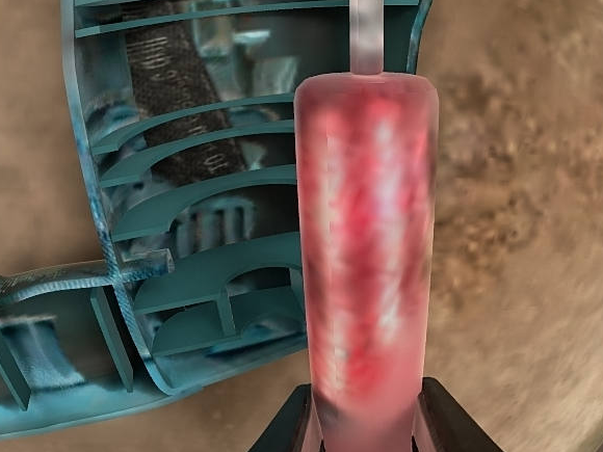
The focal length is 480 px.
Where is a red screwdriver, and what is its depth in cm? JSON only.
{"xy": [384, 157], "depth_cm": 6.3}
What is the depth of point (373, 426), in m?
0.083
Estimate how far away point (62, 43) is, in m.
0.068
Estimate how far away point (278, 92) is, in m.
0.114
